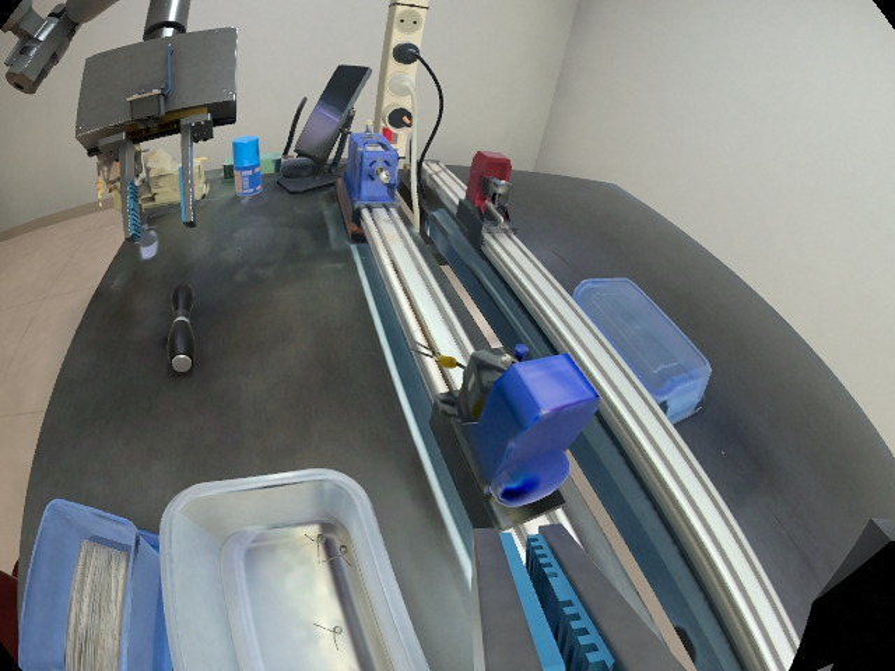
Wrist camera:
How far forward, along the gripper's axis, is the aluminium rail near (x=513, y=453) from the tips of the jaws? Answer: 0.06 m
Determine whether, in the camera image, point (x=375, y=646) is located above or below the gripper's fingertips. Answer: below
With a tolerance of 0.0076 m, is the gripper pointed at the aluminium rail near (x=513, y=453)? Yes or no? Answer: no
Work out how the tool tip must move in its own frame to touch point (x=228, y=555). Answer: left by 0.13 m, down by 0.06 m and forward by 0.08 m
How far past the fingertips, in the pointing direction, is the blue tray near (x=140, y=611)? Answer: 0.03 m
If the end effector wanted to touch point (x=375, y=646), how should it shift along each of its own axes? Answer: left by 0.05 m, down by 0.09 m and forward by 0.07 m
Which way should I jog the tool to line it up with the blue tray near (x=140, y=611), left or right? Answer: left
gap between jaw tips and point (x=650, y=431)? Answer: 0.19 m
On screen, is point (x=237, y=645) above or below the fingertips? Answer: below
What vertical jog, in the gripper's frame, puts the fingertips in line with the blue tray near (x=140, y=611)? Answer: down by 0.07 m
